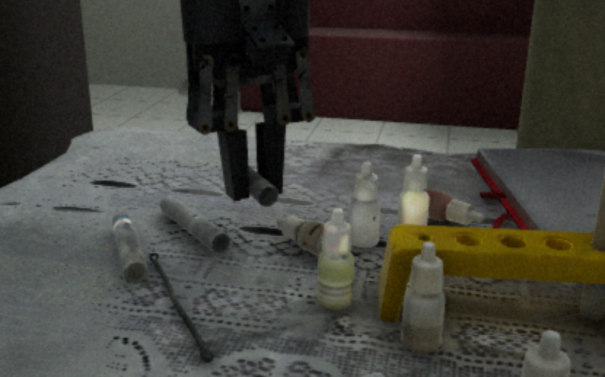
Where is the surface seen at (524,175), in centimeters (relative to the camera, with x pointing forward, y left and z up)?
(66.5, -20.7, 1.2)

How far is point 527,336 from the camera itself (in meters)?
0.437

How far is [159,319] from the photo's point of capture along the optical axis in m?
0.446

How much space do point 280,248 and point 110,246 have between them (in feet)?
0.439

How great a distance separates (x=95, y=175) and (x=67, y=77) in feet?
4.049

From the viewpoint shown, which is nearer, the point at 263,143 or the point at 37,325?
the point at 37,325

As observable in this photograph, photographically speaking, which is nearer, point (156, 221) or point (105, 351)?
point (105, 351)

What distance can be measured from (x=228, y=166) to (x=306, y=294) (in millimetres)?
119

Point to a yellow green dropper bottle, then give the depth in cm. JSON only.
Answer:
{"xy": [338, 280], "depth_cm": 45.1}

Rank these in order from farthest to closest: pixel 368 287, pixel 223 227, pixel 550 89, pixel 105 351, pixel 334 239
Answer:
1. pixel 550 89
2. pixel 223 227
3. pixel 368 287
4. pixel 334 239
5. pixel 105 351

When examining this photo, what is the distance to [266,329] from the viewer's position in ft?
1.437

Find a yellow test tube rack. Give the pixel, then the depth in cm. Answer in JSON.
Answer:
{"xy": [550, 261], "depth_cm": 42.8}

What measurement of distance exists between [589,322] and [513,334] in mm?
54

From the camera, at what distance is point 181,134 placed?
0.821 m

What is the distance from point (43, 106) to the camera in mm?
1718

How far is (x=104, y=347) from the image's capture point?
1.367 ft

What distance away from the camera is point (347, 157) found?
2.455ft

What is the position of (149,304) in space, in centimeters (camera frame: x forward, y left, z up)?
(46.3, 10.2, -7.8)

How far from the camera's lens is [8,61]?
1.563 m
